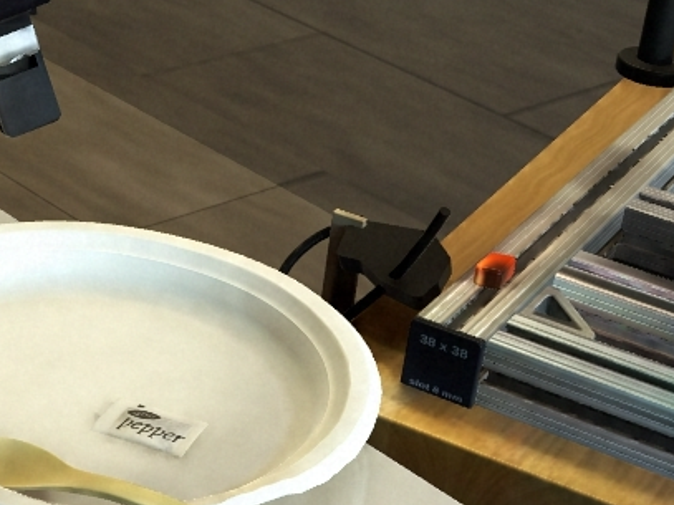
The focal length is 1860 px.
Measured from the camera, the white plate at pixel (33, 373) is 73.2cm away.
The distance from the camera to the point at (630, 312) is 94.1cm.
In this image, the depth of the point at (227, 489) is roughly 67.8cm.
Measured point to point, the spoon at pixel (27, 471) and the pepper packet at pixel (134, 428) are 5.3cm apart.
